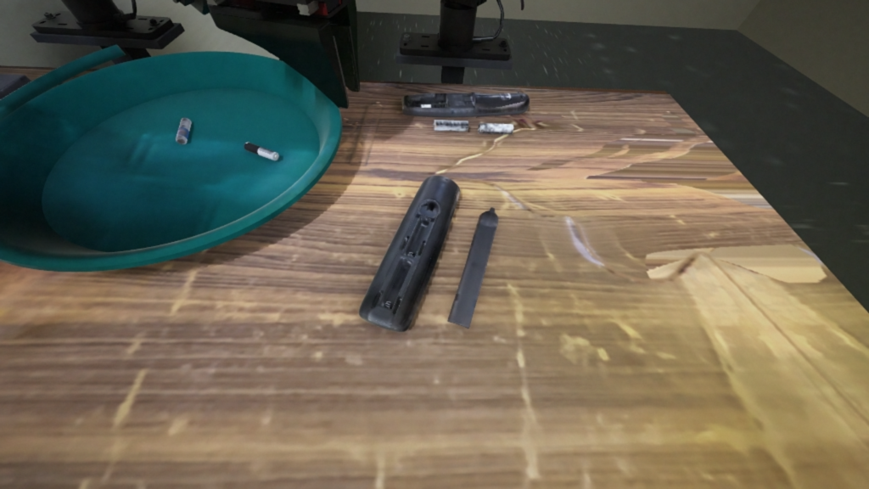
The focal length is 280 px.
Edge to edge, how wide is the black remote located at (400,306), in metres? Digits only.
0.049
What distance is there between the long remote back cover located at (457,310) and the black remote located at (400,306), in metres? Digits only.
0.055
